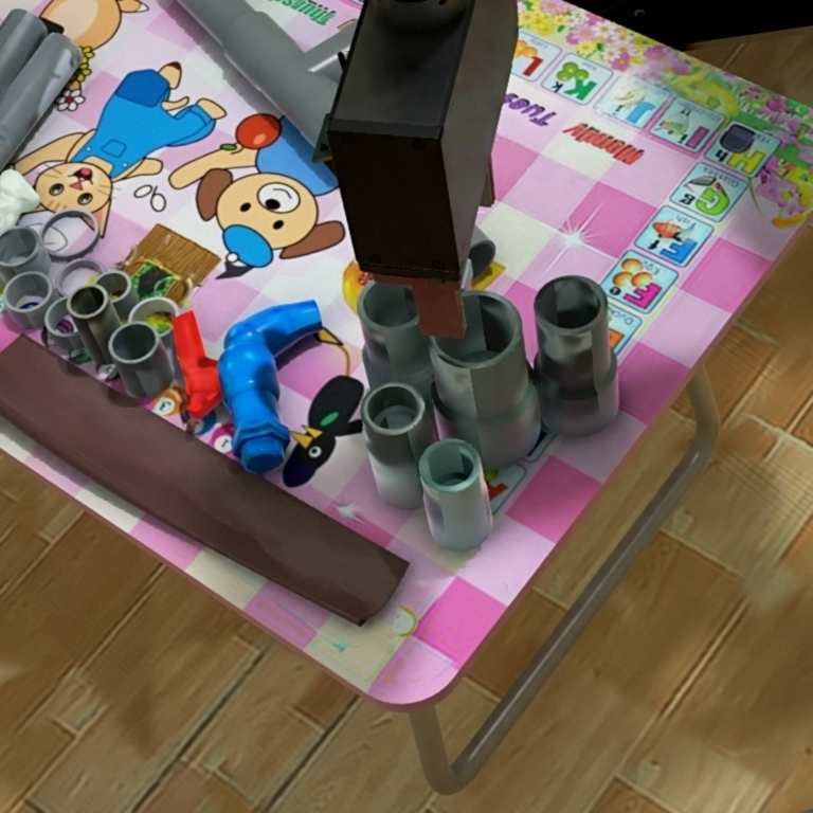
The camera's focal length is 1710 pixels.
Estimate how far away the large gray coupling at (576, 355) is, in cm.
88.7
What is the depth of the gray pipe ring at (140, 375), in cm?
97.7
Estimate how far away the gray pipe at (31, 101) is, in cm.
101.0
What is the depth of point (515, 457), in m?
0.906
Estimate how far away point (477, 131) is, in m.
0.693
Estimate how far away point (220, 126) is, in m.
1.068
